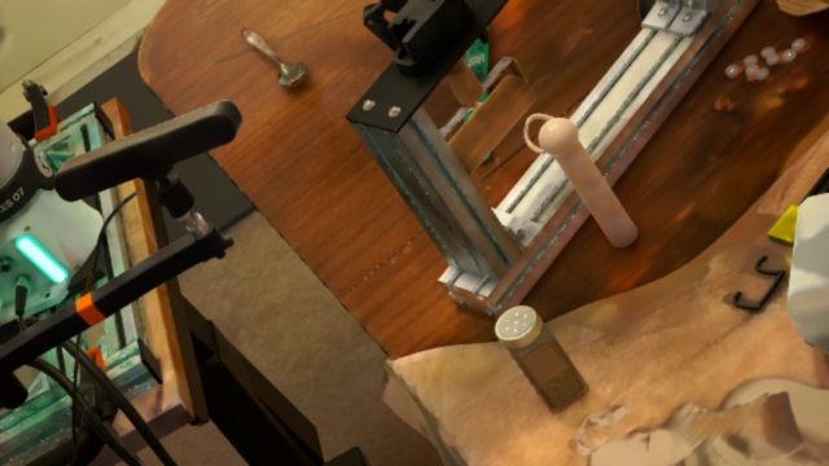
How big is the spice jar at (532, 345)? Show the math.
Physical span ~ 11.5 cm
Edges: (507, 310), (573, 403)
Span in the image = sqrt((573 - 507)**2 + (403 - 310)**2) = 114 px
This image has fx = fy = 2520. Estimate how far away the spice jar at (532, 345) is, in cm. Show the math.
Distance from the camera = focal length * physical span / span in the image = 2520 * 11.5 / 114 = 254.2 cm
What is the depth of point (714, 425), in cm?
233.5
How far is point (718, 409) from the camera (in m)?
2.345
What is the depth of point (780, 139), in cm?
255.7
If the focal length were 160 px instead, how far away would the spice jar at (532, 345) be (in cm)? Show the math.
Distance from the camera = focal length * physical span / span in the image = 160 * 11.5 / 114 = 16.1 cm
